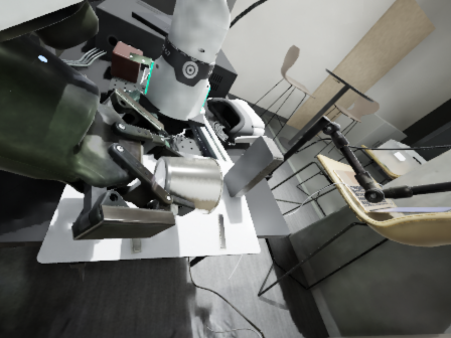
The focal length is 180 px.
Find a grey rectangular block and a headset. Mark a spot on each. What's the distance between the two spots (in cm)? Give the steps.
Grey rectangular block: pixel (244, 171), depth ≈ 32.6 cm
Headset: pixel (241, 118), depth ≈ 55.5 cm
Difference across the image ≈ 16.5 cm
Depth difference = 55.5 − 32.6 = 22.9 cm
Straight-line distance = √(difference across the image² + depth difference²) = √(16.5² + 22.9²) = 28.2 cm
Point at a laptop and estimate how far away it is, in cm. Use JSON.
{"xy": [357, 193], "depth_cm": 78.6}
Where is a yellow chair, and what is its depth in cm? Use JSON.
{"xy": [430, 223], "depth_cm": 56.5}
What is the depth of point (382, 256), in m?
0.98
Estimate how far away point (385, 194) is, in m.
0.37
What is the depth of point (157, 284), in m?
0.89
